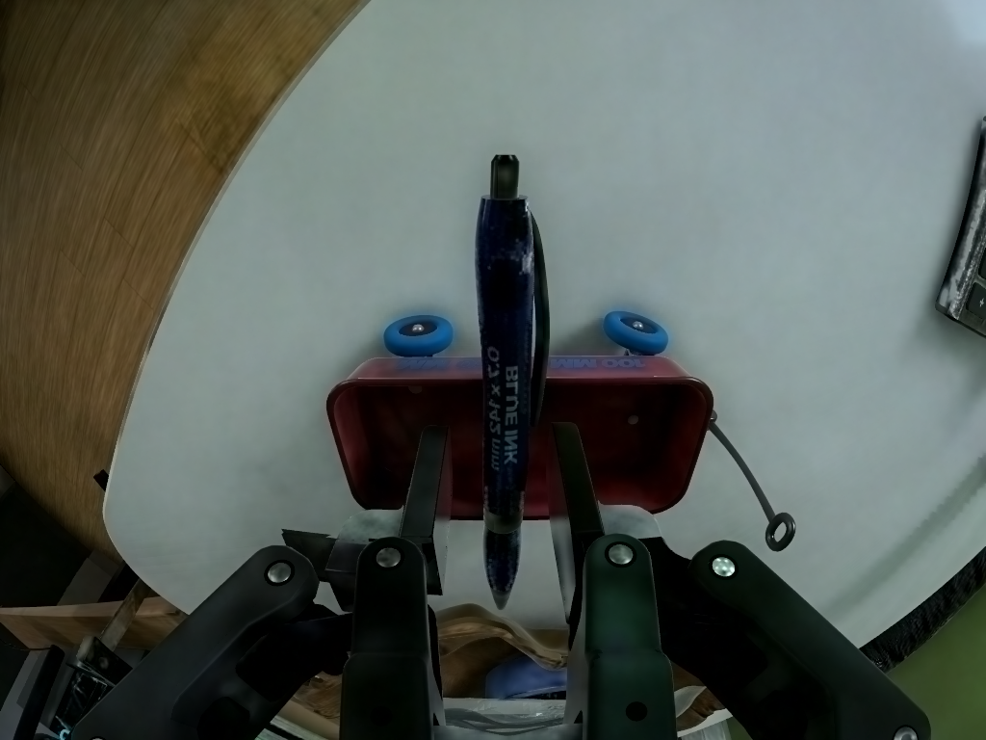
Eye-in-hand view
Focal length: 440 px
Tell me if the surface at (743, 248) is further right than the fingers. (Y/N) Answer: Y
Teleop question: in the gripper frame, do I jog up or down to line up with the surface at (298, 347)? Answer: up
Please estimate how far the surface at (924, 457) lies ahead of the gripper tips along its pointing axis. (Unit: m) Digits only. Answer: 0.042
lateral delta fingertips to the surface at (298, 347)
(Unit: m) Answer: left 0.071
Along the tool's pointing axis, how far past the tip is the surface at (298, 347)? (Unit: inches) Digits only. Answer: 1.6
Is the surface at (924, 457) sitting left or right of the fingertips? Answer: right
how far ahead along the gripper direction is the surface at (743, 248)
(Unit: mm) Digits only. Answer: 42
